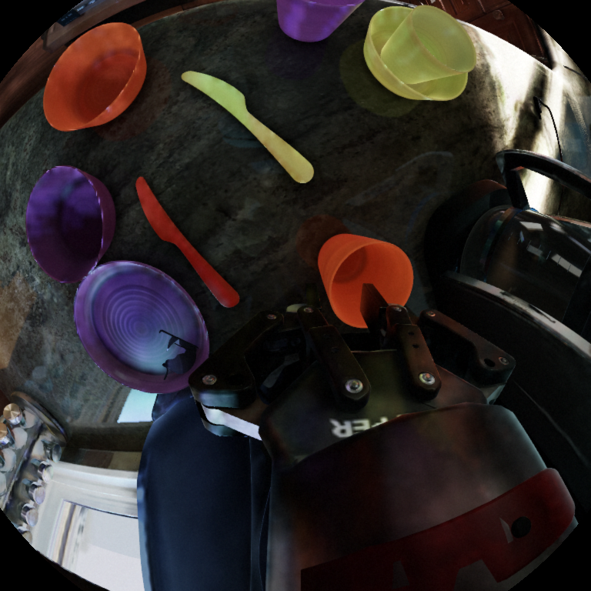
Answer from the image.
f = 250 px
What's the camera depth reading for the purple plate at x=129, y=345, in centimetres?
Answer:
27.3 cm
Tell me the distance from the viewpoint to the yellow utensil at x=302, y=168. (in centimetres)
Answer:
21.9 cm
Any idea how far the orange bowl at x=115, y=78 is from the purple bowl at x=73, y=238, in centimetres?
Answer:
18.6 cm
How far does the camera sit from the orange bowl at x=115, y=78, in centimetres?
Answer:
14.2 cm
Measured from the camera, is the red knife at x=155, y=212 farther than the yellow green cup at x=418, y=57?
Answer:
yes
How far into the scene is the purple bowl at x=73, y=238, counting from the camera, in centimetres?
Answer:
20.5 cm
